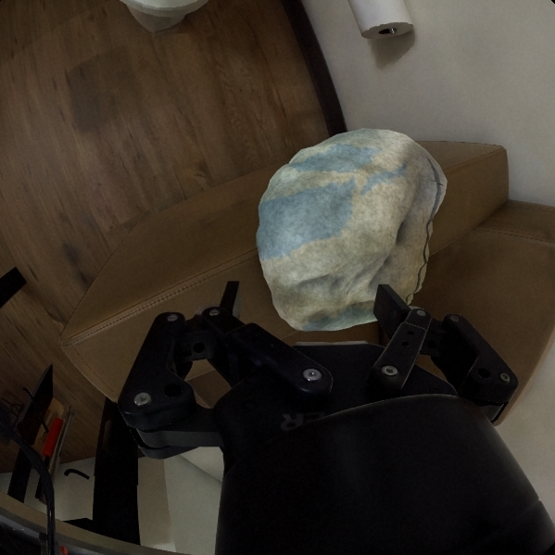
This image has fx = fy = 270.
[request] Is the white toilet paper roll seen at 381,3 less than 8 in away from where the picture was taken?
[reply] No
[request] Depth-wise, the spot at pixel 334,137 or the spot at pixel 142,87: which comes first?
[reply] spot at pixel 334,137
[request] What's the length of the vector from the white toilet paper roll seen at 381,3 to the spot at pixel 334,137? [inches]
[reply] 17.0
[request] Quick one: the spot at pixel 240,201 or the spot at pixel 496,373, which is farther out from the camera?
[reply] spot at pixel 240,201
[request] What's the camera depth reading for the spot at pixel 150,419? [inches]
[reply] 2.5
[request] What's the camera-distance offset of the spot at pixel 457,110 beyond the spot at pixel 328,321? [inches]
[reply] 7.4
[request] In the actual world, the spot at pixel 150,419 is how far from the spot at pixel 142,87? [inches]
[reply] 37.2
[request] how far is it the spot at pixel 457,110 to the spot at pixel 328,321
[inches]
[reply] 21.3
